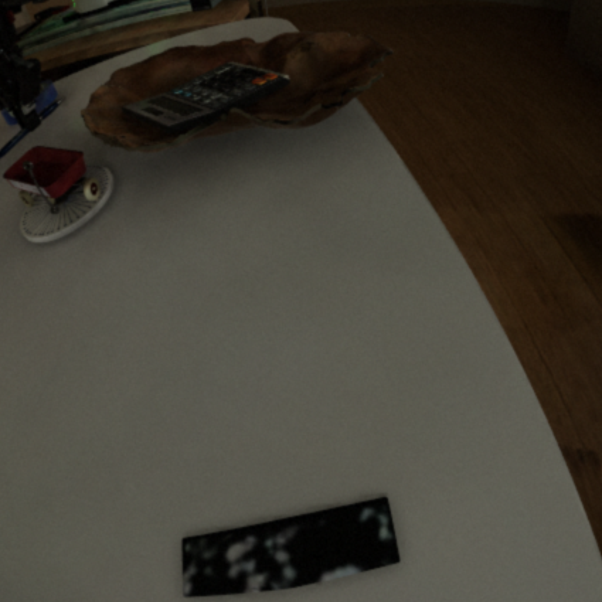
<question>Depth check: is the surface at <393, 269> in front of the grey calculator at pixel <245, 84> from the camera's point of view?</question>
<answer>yes</answer>
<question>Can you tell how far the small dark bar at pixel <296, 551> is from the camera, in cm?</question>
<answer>19.1</answer>
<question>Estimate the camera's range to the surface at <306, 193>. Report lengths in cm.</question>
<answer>34.8</answer>
